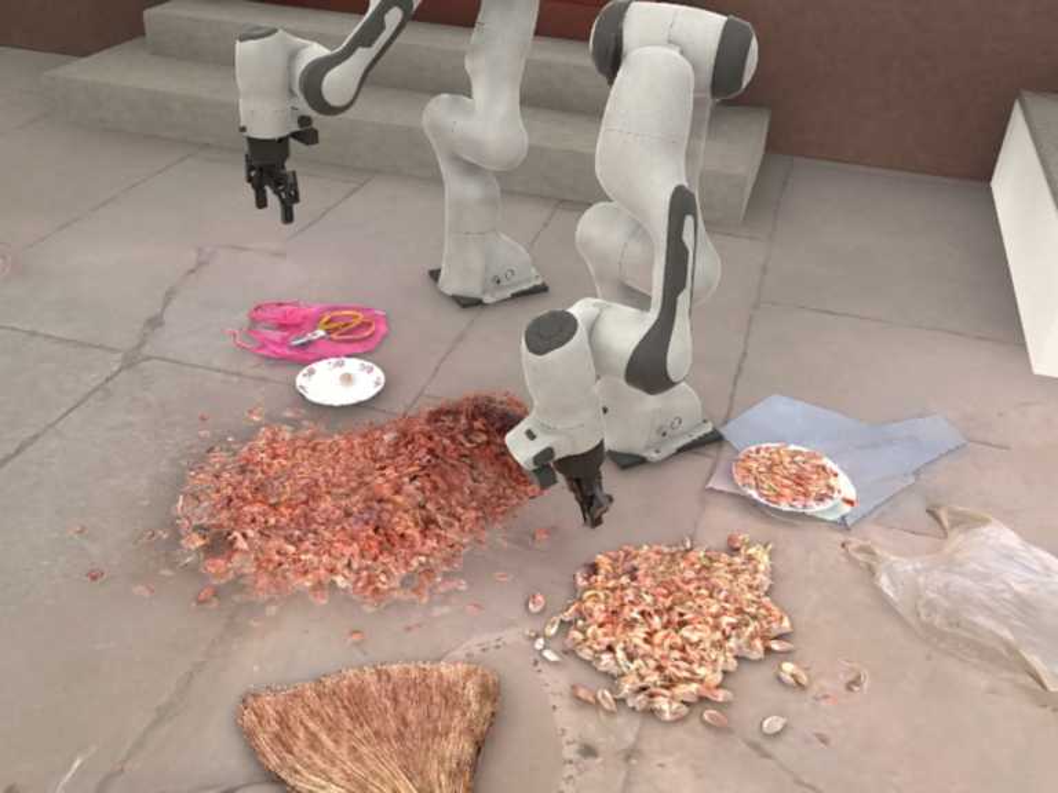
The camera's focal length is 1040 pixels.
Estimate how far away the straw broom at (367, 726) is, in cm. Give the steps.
Real span ~ 28.9 cm
Opposite edges: (242, 726), (493, 726)
Apparent span = 493 - 242 = 251 px
Depth = focal length * real span / apparent span = 1040 * 28.9 / 251 = 119.7 cm
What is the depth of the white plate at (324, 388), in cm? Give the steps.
Real span ~ 15.4 cm
Opposite edges: (296, 381), (384, 381)
Apparent span = 384 - 296 = 88 px
Depth = focal length * real span / apparent span = 1040 * 15.4 / 88 = 182.0 cm
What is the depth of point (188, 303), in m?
2.103
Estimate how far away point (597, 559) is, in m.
1.497
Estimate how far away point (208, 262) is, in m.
2.266
